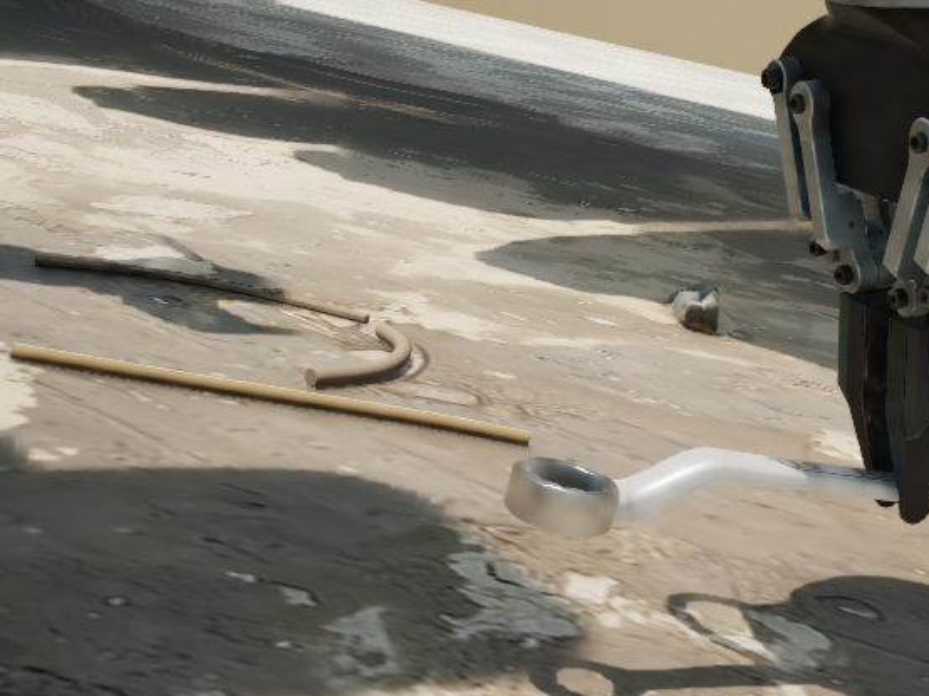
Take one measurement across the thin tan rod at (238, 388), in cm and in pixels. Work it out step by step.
Actual size ≈ 19.0 cm
Edges: (11, 350), (529, 438)
Size in the image = √((529 - 11)² + (438 - 350)²) = 525 px
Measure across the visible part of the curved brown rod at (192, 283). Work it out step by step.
Actual size ≈ 15.2 cm
Edges: (35, 256), (368, 314)
Size in the image = √((368 - 35)² + (314 - 256)²) = 338 px
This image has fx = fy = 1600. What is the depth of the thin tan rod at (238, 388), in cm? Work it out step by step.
Distance from the camera = focal length × actual size / size in the image = 1600 × 19.0 / 525 = 57.9 cm
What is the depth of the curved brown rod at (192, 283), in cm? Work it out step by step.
Distance from the camera = focal length × actual size / size in the image = 1600 × 15.2 / 338 = 72.0 cm
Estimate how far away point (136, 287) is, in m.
0.73
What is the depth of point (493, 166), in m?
1.50
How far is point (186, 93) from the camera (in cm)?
158.5
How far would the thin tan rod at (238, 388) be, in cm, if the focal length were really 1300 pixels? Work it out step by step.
Distance from the camera = focal length × actual size / size in the image = 1300 × 19.0 / 525 = 47.0 cm
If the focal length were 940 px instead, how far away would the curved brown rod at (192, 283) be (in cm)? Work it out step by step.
Distance from the camera = focal length × actual size / size in the image = 940 × 15.2 / 338 = 42.3 cm
